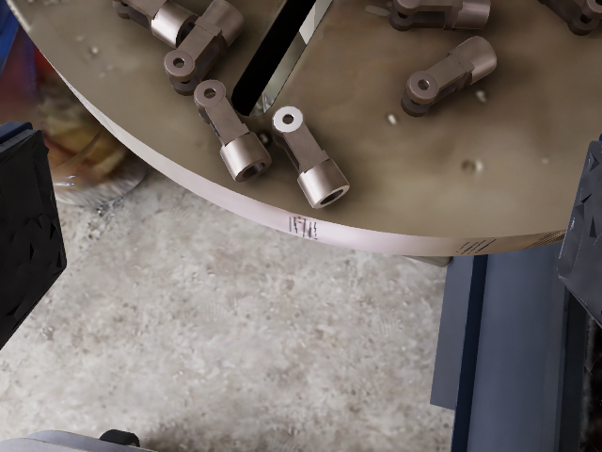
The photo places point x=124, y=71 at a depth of nineteen centimetres.
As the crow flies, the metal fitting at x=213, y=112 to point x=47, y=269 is nine centimetres.
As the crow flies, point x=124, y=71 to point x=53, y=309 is ninety-five centimetres.
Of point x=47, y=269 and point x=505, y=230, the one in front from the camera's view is point x=47, y=269.
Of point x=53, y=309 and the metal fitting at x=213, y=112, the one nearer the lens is the metal fitting at x=213, y=112.
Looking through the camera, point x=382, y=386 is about ninety-nine centimetres away.
